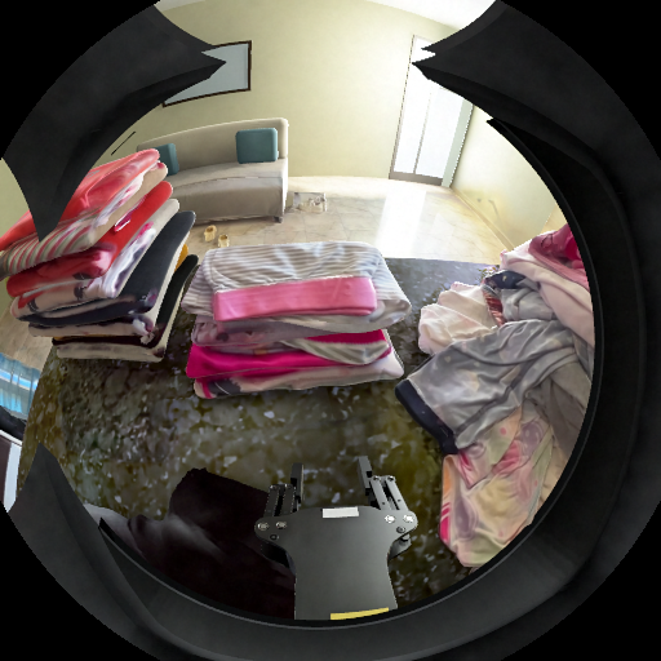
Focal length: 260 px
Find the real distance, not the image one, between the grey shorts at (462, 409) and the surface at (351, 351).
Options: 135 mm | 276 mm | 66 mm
135 mm
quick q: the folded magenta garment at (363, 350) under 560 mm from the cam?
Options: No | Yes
Yes
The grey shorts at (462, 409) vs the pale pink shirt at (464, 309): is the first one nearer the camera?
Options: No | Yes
Yes
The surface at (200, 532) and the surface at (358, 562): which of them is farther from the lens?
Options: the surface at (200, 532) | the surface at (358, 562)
the surface at (200, 532)
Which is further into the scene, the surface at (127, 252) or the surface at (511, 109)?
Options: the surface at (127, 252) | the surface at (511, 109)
the surface at (127, 252)
